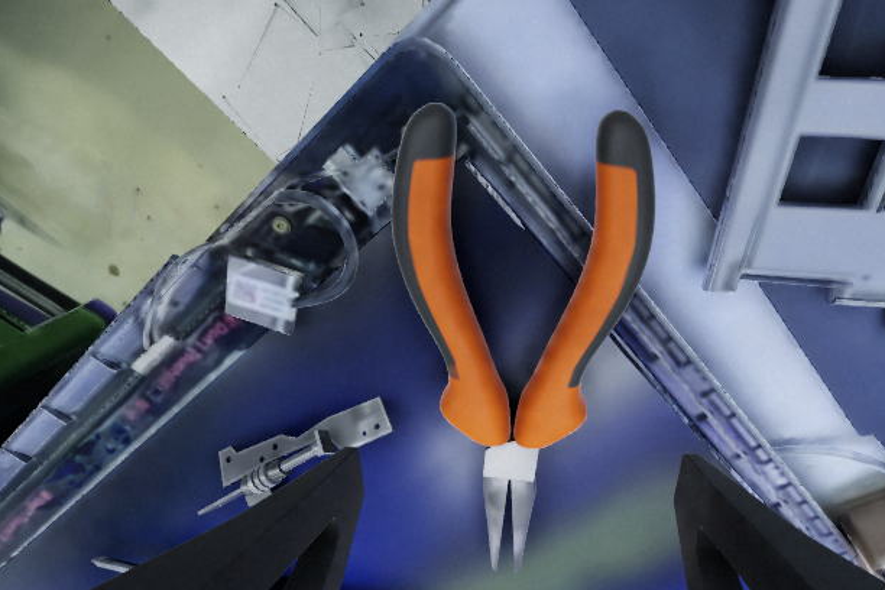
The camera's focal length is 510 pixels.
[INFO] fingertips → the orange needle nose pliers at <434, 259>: 5.9 centimeters.
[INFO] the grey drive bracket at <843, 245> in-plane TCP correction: Right by 9.0 centimeters; up by 3.4 centimeters.
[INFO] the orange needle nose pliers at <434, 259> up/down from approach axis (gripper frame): Up by 3.3 centimeters.
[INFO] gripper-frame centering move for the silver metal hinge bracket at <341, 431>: Left by 6.3 centimeters; down by 3.5 centimeters.
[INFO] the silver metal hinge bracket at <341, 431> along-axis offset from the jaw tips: 5.3 centimeters.
